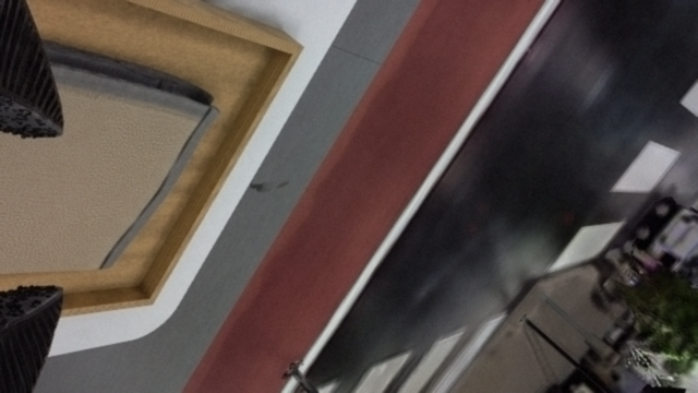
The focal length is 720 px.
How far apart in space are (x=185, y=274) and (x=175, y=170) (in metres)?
0.181

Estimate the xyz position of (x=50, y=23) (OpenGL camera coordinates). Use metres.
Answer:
(-0.166, 0.096, -0.400)

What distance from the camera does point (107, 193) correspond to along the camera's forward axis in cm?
48.8

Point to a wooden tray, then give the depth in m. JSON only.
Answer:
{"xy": [117, 299], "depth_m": 0.586}

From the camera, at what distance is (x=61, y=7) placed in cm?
39.8

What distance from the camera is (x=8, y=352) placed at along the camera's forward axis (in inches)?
6.02

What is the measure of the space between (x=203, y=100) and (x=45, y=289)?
339mm

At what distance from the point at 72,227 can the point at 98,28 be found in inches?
5.64

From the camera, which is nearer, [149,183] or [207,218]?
[149,183]

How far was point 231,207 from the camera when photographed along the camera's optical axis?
0.658 metres

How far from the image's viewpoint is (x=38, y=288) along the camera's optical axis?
0.607 feet

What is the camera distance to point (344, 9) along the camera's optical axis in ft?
1.930

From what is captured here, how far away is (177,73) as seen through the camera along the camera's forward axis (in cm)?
49.2

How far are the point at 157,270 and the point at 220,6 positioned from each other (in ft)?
0.779

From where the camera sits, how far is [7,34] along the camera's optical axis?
0.150 meters

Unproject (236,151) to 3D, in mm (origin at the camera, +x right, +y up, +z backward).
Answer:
(-89, 36, -565)

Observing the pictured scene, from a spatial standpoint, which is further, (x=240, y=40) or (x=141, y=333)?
(x=141, y=333)

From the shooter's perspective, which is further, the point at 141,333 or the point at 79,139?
the point at 141,333
